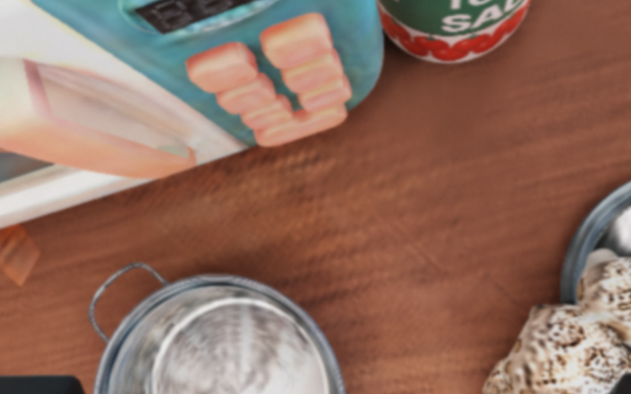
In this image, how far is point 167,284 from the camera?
23.2 cm

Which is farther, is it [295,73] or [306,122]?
[306,122]

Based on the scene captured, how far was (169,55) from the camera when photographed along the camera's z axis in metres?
0.148

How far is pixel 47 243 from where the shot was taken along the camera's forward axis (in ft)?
0.892

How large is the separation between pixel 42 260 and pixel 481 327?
0.645 ft

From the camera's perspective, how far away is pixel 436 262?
0.238m

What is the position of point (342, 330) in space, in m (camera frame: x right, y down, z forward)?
(0.011, 0.055, 0.242)

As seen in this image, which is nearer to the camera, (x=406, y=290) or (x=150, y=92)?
(x=150, y=92)

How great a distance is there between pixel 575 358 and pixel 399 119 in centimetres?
11.3

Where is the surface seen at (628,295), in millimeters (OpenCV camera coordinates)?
(102, 32, 192)

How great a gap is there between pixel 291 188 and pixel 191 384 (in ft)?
0.308

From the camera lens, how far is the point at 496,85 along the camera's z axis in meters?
0.242

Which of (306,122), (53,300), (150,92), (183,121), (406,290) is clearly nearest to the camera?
(150,92)

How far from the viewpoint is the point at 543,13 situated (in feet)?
0.796

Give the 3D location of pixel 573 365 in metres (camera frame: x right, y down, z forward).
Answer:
(0.085, 0.055, 0.193)

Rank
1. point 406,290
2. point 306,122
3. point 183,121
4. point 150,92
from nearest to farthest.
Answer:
point 150,92 → point 183,121 → point 306,122 → point 406,290

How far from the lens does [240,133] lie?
223 millimetres

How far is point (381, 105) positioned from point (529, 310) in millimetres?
102

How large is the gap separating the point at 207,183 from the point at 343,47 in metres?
0.111

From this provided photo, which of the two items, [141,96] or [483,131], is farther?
[483,131]

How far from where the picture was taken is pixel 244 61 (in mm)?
152

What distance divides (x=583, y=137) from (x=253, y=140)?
13.1 centimetres

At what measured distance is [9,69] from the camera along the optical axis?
0.134m
